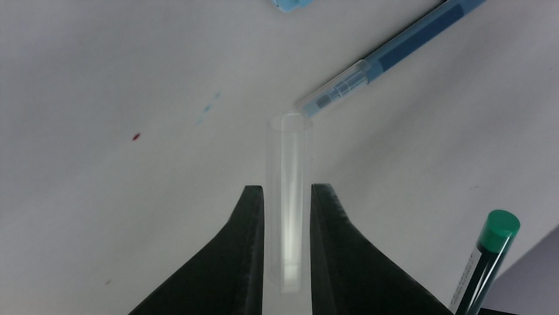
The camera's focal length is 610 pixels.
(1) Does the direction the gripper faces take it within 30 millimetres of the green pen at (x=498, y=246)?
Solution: nope
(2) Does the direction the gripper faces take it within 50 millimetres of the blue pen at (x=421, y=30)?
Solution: nope
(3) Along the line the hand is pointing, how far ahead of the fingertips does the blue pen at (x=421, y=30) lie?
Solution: Roughly 14.4 centimetres ahead of the tips.
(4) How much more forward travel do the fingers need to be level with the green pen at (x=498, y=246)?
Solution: Around 3.4 centimetres forward.
